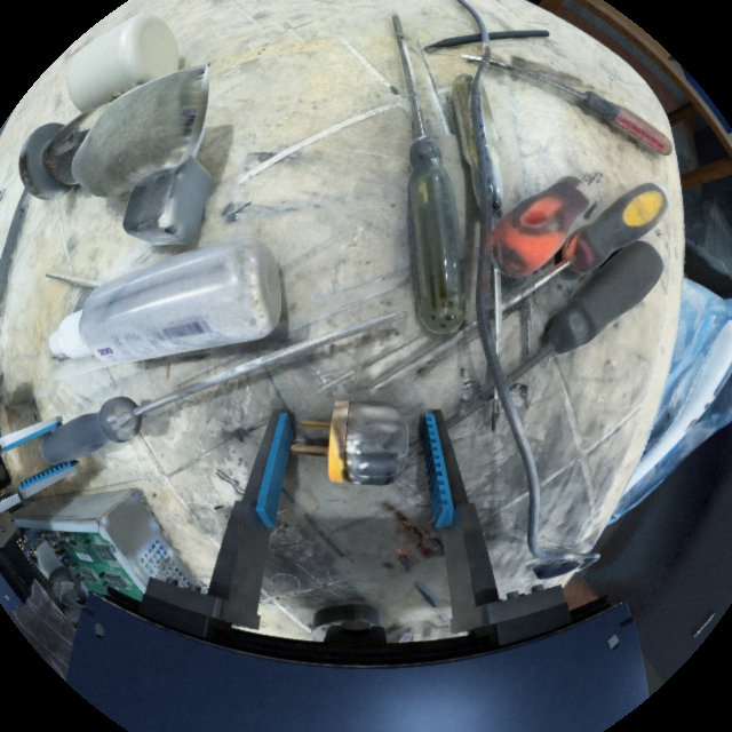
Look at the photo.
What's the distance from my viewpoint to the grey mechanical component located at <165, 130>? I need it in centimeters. Around 7.8 centimeters
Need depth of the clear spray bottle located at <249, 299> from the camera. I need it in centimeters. Around 9.7 centimeters
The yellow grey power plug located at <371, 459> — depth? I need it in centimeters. Around 11.1 centimeters
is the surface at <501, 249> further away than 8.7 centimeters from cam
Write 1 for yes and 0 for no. 1
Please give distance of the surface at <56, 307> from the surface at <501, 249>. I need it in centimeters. Around 28.2 centimeters
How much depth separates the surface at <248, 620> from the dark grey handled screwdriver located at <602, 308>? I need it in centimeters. Around 4.5 centimeters
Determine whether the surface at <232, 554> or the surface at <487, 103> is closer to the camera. The surface at <232, 554>
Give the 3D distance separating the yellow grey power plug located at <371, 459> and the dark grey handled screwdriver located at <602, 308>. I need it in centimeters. Around 12.9 centimeters
